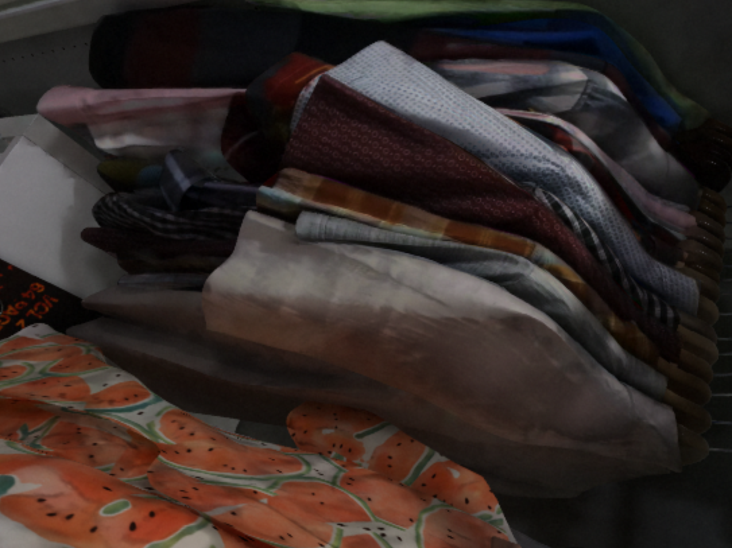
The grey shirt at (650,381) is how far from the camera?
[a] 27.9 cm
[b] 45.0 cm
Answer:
[b]
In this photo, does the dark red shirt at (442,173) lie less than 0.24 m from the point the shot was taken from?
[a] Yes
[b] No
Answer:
[b]
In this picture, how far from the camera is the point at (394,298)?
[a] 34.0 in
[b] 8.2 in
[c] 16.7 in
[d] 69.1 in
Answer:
[c]
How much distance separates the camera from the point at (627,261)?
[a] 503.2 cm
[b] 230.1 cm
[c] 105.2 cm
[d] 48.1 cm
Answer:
[d]
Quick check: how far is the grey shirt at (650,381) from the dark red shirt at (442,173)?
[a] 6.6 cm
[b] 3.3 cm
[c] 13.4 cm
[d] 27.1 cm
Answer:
[d]
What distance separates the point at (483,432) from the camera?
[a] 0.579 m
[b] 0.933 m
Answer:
[a]
